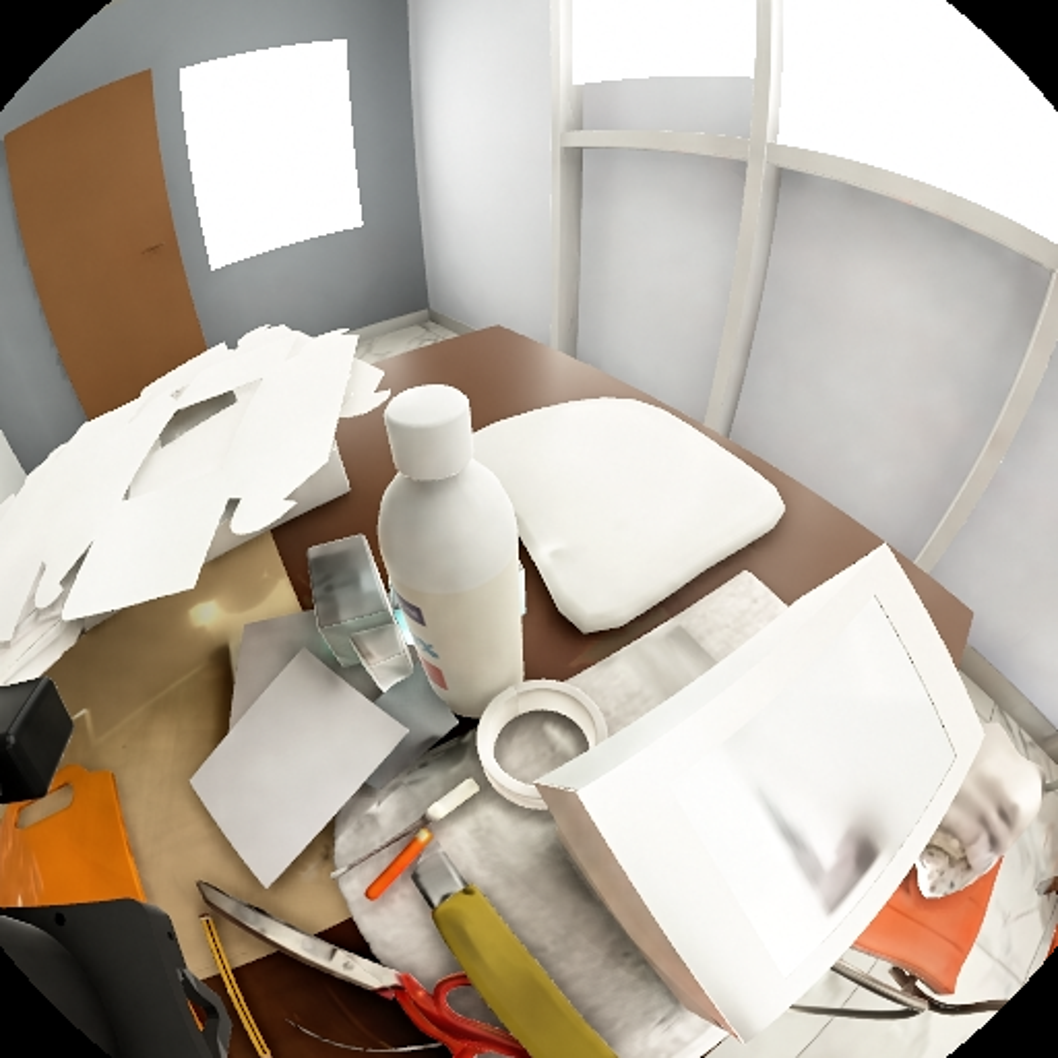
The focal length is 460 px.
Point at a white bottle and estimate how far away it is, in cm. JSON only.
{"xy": [437, 575], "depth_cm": 15.4}
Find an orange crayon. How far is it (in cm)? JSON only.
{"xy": [397, 862], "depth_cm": 17.3}
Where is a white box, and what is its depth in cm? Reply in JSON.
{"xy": [784, 782], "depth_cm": 11.8}
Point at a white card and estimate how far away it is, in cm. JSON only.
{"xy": [294, 763], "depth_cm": 19.8}
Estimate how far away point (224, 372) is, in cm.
35.1
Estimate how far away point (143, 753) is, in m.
0.204
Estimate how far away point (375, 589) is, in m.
0.246
